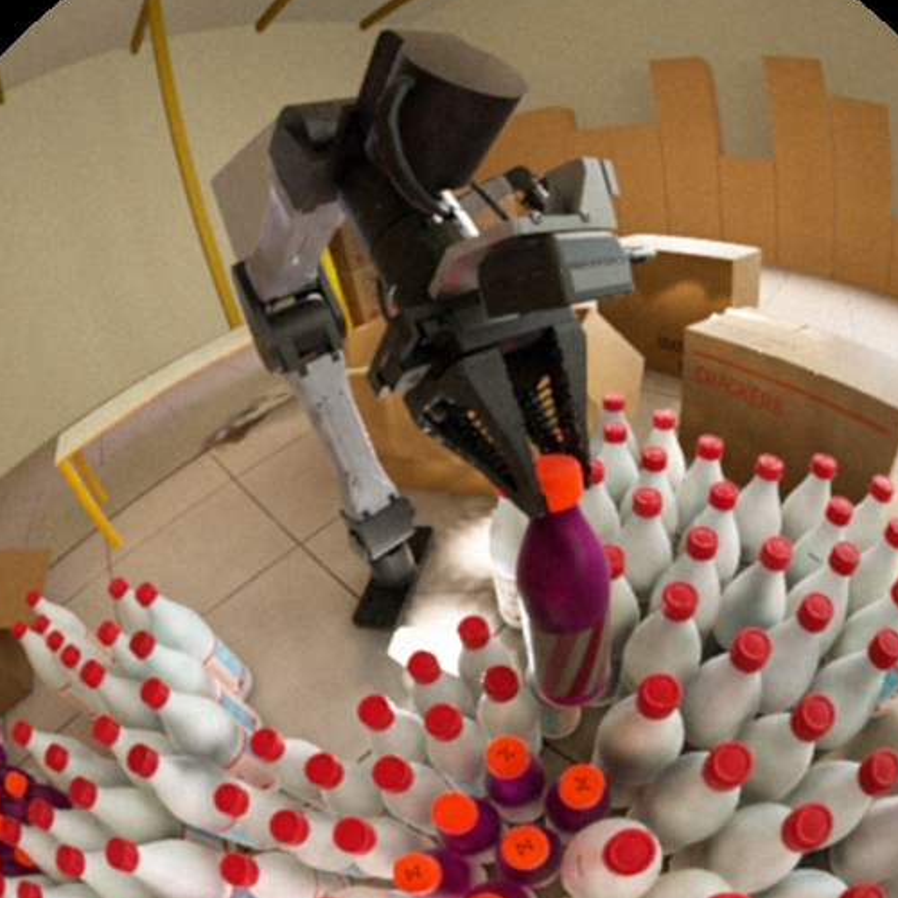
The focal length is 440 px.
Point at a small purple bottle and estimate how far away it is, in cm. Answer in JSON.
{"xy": [577, 604], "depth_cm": 21.2}
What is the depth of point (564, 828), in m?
0.26
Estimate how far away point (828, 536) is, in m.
0.31
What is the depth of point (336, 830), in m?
0.23
